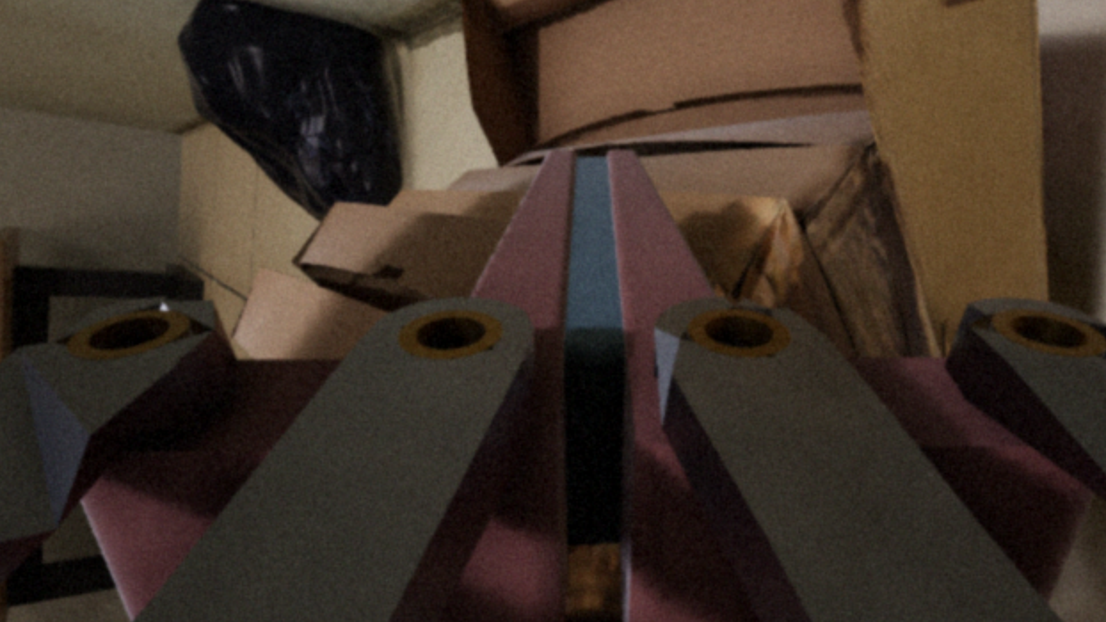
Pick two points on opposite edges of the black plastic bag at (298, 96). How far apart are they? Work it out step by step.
True size ≈ 15.8 cm
Edge pixels: (247, 152), (363, 28)
Apparent size = √((363 - 247)² + (152 - 28)²) = 170 px
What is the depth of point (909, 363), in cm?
4.7
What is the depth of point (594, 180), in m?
0.091
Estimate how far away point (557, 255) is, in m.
0.065
